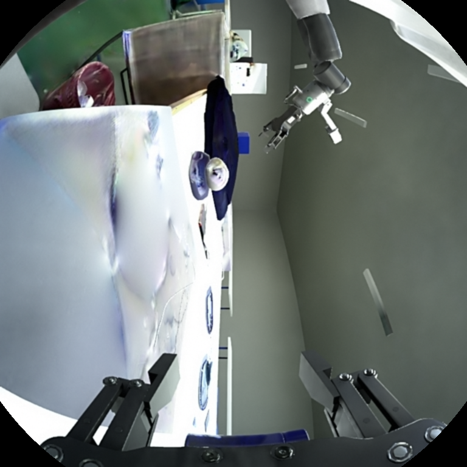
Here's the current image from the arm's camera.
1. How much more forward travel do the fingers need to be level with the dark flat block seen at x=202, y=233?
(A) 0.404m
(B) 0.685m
A
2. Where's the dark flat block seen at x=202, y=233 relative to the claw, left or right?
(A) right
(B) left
B
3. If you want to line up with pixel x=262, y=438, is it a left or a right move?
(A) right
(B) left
A
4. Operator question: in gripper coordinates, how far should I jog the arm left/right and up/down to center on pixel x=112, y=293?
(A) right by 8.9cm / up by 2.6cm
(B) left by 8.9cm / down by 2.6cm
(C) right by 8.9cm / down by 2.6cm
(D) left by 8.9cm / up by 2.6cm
D
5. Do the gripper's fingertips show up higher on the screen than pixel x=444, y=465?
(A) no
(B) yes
B
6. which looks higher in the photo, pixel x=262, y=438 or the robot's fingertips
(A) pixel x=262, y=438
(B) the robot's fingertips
B
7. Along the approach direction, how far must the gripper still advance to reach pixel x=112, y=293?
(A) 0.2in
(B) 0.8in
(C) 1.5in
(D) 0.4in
C
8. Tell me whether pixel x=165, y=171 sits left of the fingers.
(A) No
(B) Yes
B
